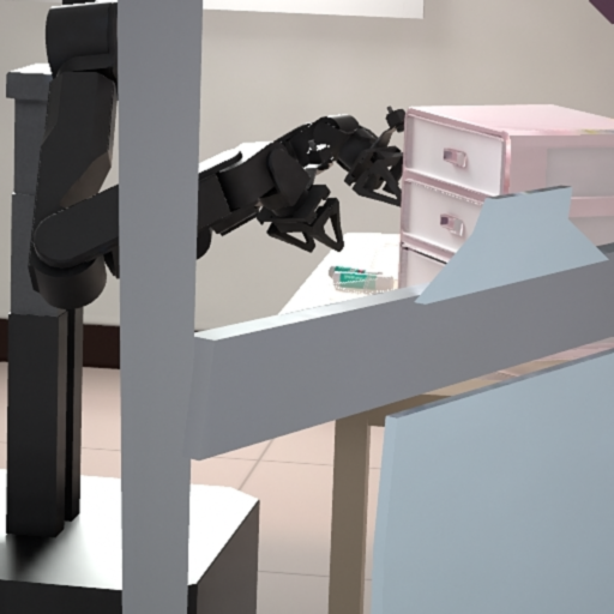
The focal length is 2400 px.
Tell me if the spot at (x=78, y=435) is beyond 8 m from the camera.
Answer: no
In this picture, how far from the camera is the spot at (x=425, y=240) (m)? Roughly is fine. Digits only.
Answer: 3.5
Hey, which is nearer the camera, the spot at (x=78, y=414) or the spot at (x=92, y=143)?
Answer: spot at (x=92, y=143)
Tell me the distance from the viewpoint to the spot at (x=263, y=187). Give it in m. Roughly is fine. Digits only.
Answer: 3.3
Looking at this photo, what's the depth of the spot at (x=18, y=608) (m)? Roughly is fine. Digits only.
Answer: 3.5
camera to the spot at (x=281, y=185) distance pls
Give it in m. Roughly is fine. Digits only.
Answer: 3.3
